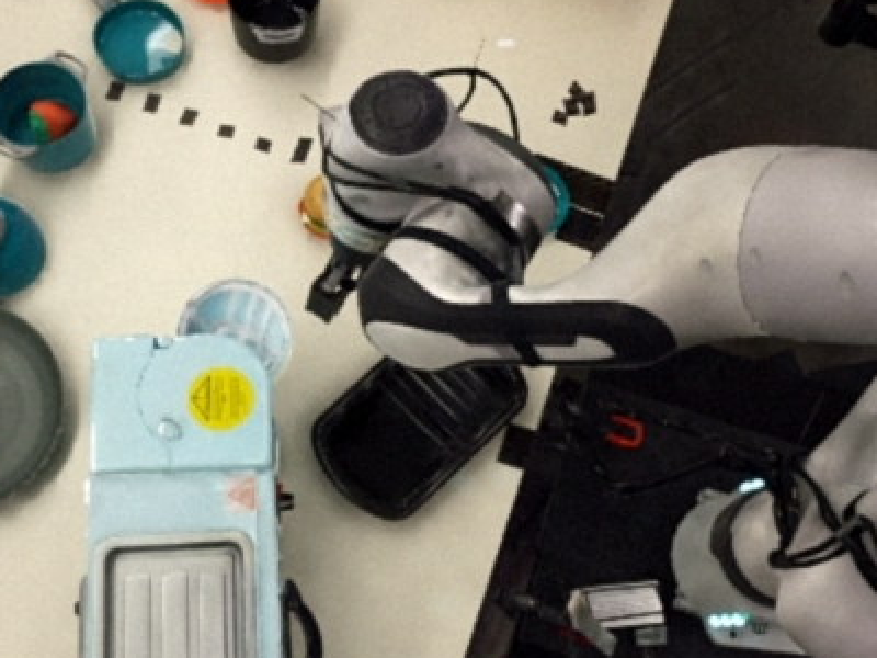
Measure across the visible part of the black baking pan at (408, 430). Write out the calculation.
Actual size ≈ 15.5 cm
Opposite edges: (371, 368), (464, 466)
Apparent size = √((464 − 371)² + (466 − 368)²) = 135 px
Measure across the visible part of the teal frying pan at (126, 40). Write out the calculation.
Actual size ≈ 9.3 cm
Opposite edges: (94, 25), (164, 2)
Apparent size = √((164 − 94)² + (25 − 2)²) = 74 px
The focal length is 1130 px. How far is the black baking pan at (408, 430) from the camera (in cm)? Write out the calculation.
Distance from the camera = focal length × actual size / apparent size = 1130 × 15.5 / 135 = 129.7 cm
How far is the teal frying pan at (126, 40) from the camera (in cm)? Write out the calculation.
Distance from the camera = focal length × actual size / apparent size = 1130 × 9.3 / 74 = 142.0 cm
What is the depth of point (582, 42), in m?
1.465
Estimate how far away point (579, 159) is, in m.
1.420
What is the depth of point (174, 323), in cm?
134.2
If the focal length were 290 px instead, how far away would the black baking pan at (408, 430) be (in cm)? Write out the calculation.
Distance from the camera = focal length × actual size / apparent size = 290 × 15.5 / 135 = 33.3 cm
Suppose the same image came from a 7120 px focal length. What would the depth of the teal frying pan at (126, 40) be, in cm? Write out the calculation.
Distance from the camera = focal length × actual size / apparent size = 7120 × 9.3 / 74 = 894.8 cm
